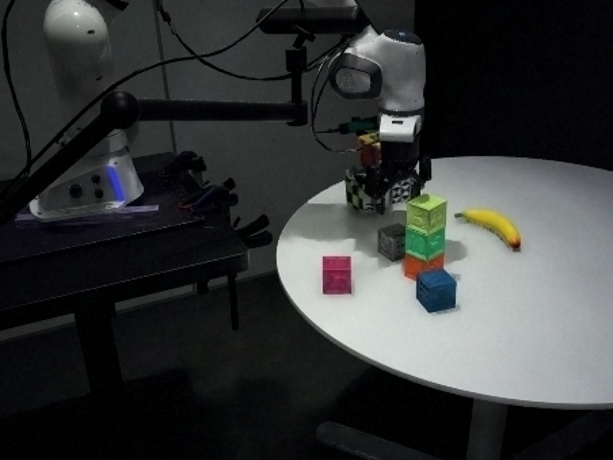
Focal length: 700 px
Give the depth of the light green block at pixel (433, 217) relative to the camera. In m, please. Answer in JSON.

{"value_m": 1.28}

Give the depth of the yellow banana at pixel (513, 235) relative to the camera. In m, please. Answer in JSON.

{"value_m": 1.43}

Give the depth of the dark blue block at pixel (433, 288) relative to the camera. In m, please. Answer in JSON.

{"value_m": 1.23}

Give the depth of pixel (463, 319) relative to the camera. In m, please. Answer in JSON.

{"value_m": 1.23}

